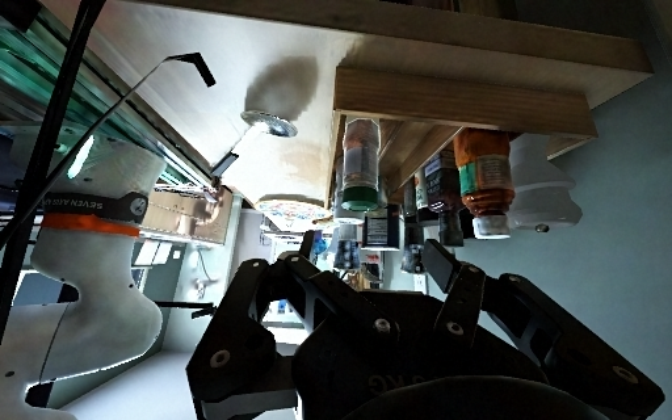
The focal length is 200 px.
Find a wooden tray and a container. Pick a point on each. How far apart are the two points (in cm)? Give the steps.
Wooden tray: at (410, 109), depth: about 18.9 cm
Container: at (358, 156), depth: about 21.9 cm
Offset across the image: about 5.7 cm
Depth offset = 21.9 - 18.9 = 3.0 cm
Straight-line distance = sqrt(offset across the image^2 + depth offset^2) = sqrt(5.7^2 + 3.0^2) = 6.4 cm
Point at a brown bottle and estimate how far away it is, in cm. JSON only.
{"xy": [492, 152], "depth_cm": 20.0}
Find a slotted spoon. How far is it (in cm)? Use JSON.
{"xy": [289, 133], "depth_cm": 27.1}
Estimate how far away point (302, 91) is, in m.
0.229
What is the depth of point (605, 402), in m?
0.063
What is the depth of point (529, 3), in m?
0.318
